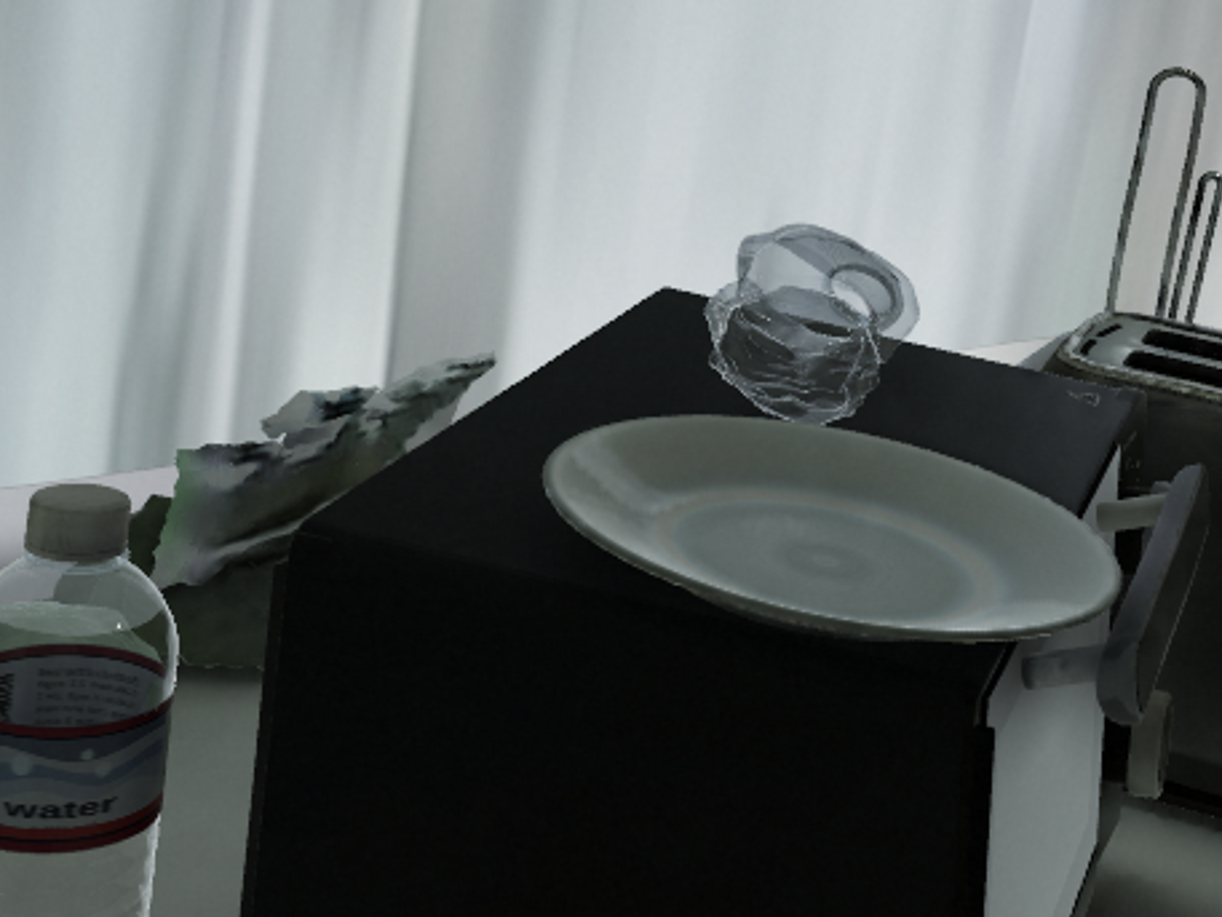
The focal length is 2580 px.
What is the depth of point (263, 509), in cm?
111.8
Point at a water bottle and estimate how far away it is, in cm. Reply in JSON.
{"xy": [38, 733], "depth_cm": 73.3}
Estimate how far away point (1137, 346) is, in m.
1.19
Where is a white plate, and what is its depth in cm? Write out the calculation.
Location: (873, 557)
Endpoints: (543, 484), (1122, 580)
Size in pixels = √((1122 − 543)² + (580 − 484)²) = 587 px
Actual size ≈ 17.0 cm
Distance = focal length × actual size ÷ size in pixels = 2580 × 17.0 ÷ 587 = 74.7 cm
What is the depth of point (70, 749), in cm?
73.7
